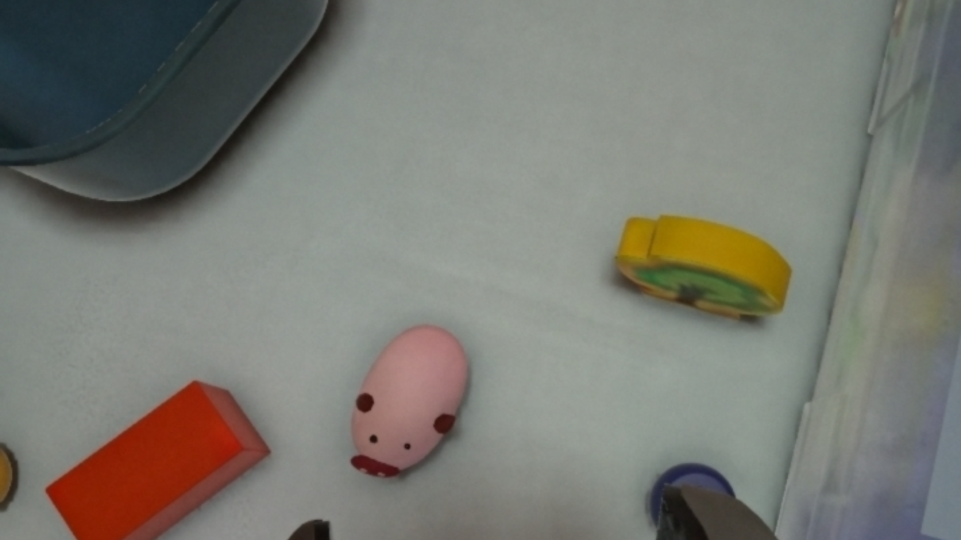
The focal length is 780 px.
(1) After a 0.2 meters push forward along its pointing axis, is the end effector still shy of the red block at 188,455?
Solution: no
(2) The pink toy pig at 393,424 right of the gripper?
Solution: no
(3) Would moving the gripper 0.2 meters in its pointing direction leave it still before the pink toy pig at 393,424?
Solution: no
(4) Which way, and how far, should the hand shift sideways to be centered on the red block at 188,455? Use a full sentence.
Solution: The left-right offset of the red block at 188,455 with respect to the end effector is 0.104 meters to the left.
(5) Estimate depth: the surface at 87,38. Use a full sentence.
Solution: From the lens, the surface at 87,38 is about 0.314 meters away.
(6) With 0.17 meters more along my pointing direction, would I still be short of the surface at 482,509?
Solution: no
